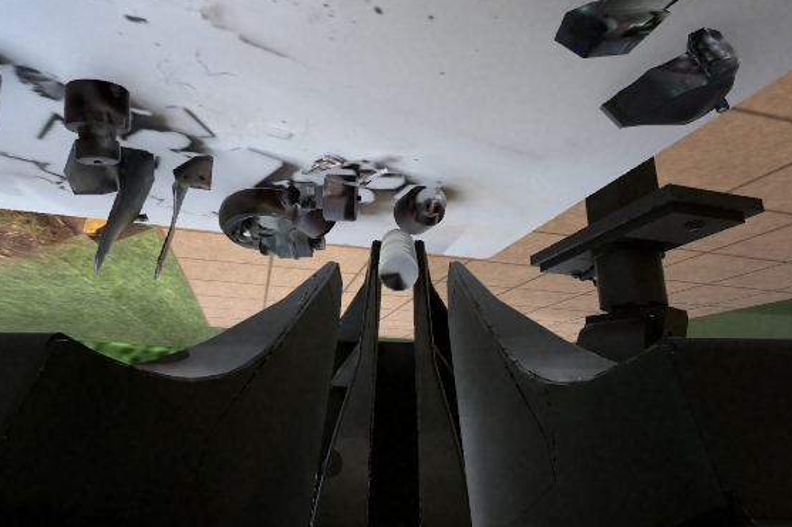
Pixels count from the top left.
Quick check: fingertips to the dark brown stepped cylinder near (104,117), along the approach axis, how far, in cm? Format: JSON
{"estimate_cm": 14.1}
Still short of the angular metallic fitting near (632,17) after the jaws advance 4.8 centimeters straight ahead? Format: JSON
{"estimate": true}
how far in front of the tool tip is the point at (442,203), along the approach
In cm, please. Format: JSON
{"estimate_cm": 19.4}
